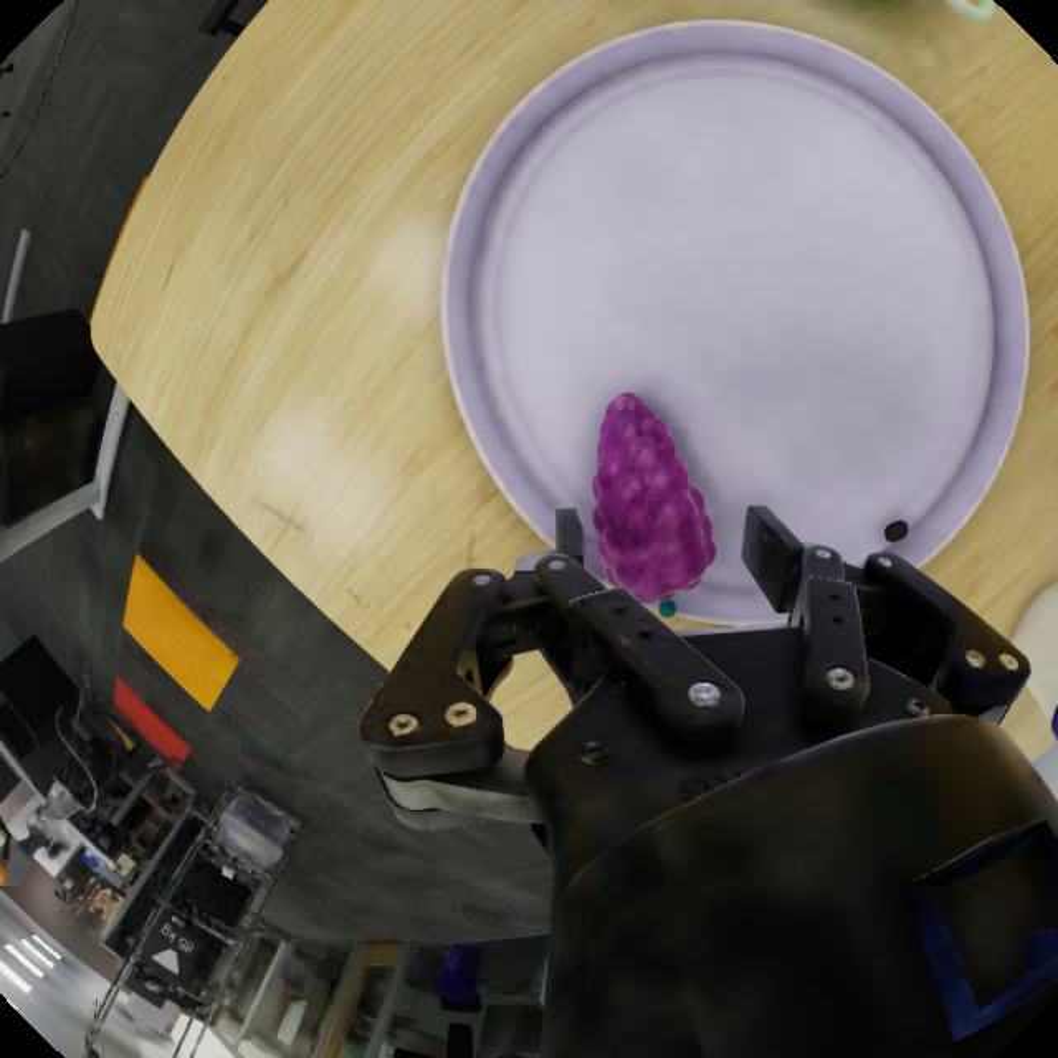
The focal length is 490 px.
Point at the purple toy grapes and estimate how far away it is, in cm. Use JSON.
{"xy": [655, 505], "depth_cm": 15.7}
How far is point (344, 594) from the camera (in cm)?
25.3
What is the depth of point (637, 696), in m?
0.080
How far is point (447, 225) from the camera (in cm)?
16.6
